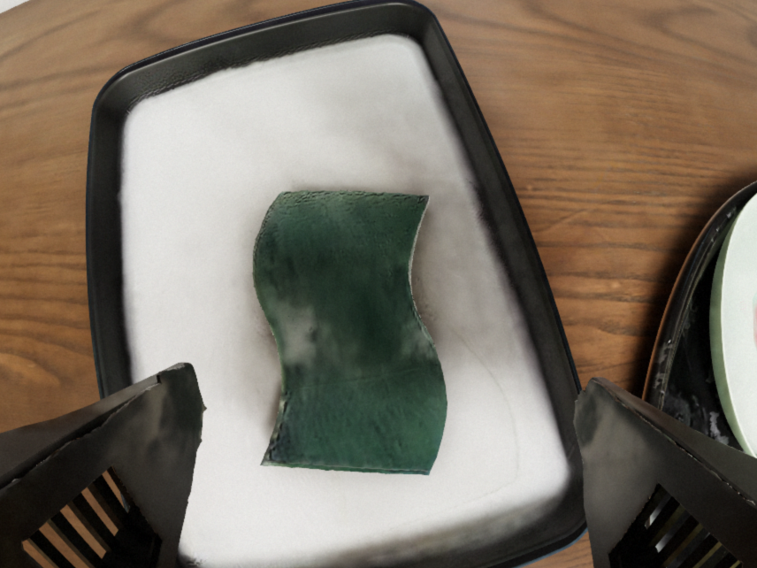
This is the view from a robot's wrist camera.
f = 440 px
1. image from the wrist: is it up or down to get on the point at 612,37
Up.
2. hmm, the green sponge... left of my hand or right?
Left.
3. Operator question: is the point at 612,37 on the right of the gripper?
Yes.
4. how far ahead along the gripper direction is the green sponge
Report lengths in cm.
About 6.7 centimeters.
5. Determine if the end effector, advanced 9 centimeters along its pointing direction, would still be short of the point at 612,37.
Yes.
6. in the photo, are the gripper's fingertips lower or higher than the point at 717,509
Higher.
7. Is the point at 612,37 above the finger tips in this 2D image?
Yes.
